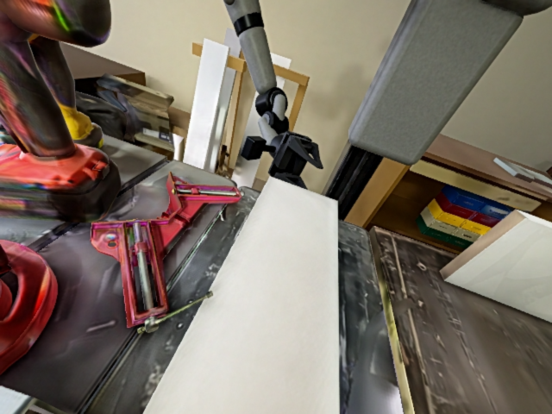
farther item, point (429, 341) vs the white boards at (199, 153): The white boards at (199, 153).
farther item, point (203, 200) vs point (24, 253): Point (203, 200).
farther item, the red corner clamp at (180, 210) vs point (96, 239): The red corner clamp at (180, 210).
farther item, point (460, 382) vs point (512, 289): Point (512, 289).
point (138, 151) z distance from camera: 36.7 cm.
